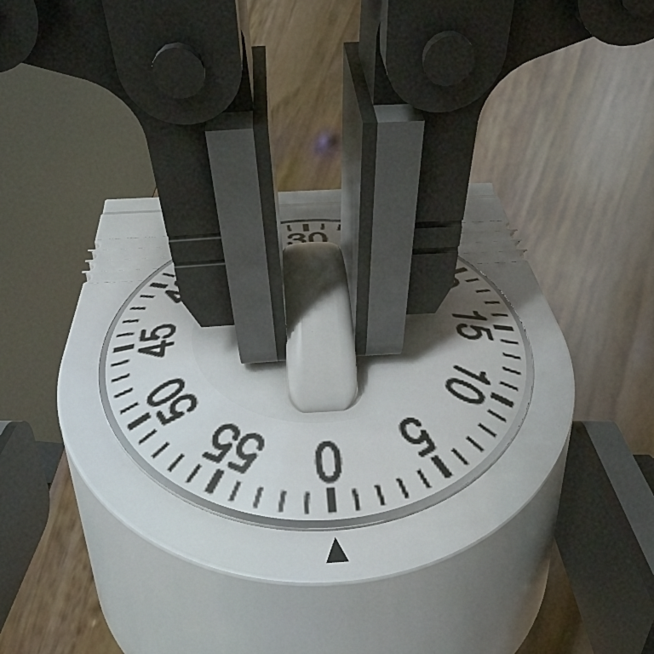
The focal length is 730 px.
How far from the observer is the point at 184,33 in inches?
2.71

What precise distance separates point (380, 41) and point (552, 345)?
2.25 inches

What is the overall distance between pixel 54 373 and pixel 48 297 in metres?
0.151

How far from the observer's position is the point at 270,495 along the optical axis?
9.1 centimetres

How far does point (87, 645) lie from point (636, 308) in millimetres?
194

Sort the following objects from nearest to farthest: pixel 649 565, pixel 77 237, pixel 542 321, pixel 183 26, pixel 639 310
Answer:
pixel 183 26 → pixel 649 565 → pixel 542 321 → pixel 639 310 → pixel 77 237

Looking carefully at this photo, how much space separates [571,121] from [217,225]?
0.156m

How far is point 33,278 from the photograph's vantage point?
142.3 centimetres

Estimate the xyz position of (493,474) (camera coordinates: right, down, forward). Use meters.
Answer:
(0.021, 0.019, 0.094)

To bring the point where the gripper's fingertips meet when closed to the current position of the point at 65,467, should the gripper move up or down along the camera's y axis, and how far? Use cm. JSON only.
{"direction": "down", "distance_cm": 2.9}

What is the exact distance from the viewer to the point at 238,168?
0.262 feet

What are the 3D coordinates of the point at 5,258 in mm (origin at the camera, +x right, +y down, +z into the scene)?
(-640, -137, 1460)

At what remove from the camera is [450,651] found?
0.313 ft

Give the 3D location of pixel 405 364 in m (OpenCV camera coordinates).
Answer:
(0.011, 0.005, 0.104)

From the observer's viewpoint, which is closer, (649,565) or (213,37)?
(213,37)

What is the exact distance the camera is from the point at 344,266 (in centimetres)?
10.5

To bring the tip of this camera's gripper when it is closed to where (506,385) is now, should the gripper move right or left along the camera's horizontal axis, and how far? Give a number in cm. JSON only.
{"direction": "right", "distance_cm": 3.0}

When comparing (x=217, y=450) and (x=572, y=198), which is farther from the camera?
(x=572, y=198)

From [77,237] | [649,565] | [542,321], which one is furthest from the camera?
[77,237]

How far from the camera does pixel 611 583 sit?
0.319 feet

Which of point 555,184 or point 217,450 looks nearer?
point 217,450

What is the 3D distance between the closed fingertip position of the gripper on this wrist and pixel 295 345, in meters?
0.034

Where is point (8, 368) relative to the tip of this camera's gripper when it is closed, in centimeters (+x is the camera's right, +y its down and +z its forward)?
(-60.4, 6.0, 127.3)

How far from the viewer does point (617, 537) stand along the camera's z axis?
95 mm

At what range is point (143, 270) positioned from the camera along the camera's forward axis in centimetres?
12.6

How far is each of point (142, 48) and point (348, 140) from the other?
0.031 metres

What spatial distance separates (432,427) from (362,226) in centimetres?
2.9
